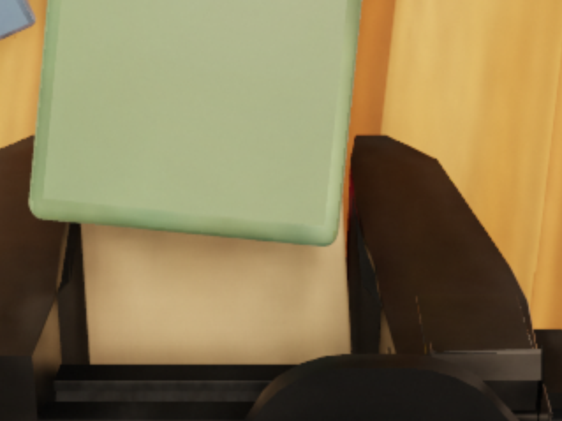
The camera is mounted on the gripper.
### Estimate, in the real 3D scene, the distance from the green block at (182, 80) to the spot at (465, 323).
Straight line: 39 mm.

### need distance the spot at (117, 69) to the spot at (171, 198)
About 13 mm apart.

### what is distance of the green block at (182, 80) to the camera
137 mm or so.

### Say how far the spot at (349, 67) is from the spot at (78, 275).
I'd say 46 mm.

### The spot at (78, 275) vs the spot at (117, 69): is the first one nearer the camera?
No

